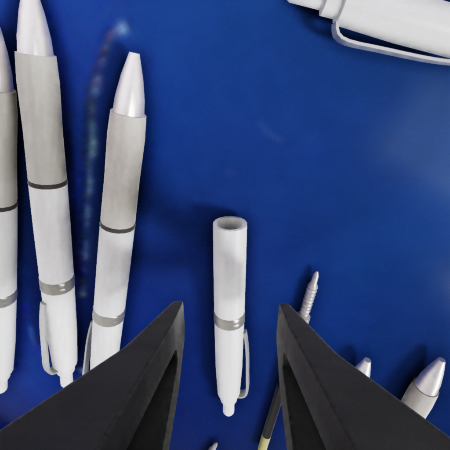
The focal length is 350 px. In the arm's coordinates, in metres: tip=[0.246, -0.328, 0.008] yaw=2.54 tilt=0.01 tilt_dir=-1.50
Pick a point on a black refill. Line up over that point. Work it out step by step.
Black refill: at (270, 420)
Going straight down, the gripper lands at: (231, 295)
Gap right in the picture ≈ 0.019 m
Gap up in the picture ≈ -0.078 m
Picture right, in the arm's axes = (cos(yaw), sin(yaw)) = (cos(2.54), sin(2.54)) = (-0.824, 0.566)
Picture up, in the arm's axes = (-sin(yaw), cos(yaw)) = (-0.566, -0.824)
Move = gap right × picture right + gap up × picture up = 0.019 × (-0.824, 0.566) + (-0.078) × (-0.566, -0.824) = (0.028, 0.075) m
Goal = tip + move = (0.246, -0.328) + (0.028, 0.075) = (0.274, -0.253) m
Distance to move = √(0.028² + 0.075²) = 0.080 m
Lined up already (within 0.02 m)? 0.080 ≥ 0.02, so no
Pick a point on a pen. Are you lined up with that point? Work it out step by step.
Pen: at (57, 268)
Going straight down, the gripper lands at: (231, 295)
Gap right in the picture ≈ -0.061 m
Gap up in the picture ≈ 0.009 m
Picture right, in the arm's axes = (cos(yaw), sin(yaw)) = (cos(2.54), sin(2.54)) = (-0.824, 0.566)
Picture up, in the arm's axes = (-sin(yaw), cos(yaw)) = (-0.566, -0.824)
Move = gap right × picture right + gap up × picture up = -0.061 × (-0.824, 0.566) + 0.009 × (-0.566, -0.824) = (0.045, -0.042) m
Goal = tip + move = (0.246, -0.328) + (0.045, -0.042) = (0.291, -0.370) m
Distance to move = √(0.045² + (-0.042)²) = 0.062 m
Lined up (within 0.02 m)? 0.062 ≥ 0.02, so no
